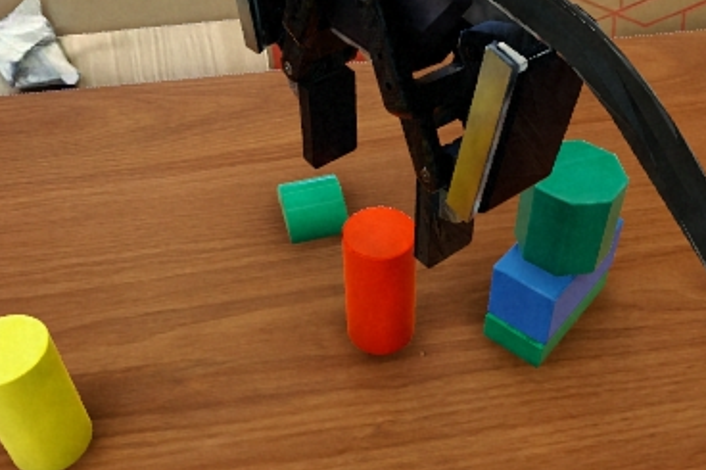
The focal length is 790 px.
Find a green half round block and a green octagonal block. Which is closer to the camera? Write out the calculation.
Green half round block: at (323, 194), depth ≈ 39.2 cm
Green octagonal block: at (563, 217), depth ≈ 29.7 cm
Depths: 29.7 < 39.2
Closer: green octagonal block
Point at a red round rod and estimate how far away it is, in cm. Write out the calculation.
Location: (380, 309)
Edge pixels: (345, 282), (416, 279)
Apparent size = √((416 - 345)² + (282 - 279)²) = 71 px
Actual size ≈ 2.9 cm
Depth = focal length × actual size / apparent size = 790 × 2.9 / 71 = 32.3 cm
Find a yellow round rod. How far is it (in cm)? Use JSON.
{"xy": [35, 423], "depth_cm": 27.6}
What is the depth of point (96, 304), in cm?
36.1
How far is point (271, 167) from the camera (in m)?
0.435
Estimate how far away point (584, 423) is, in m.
0.318
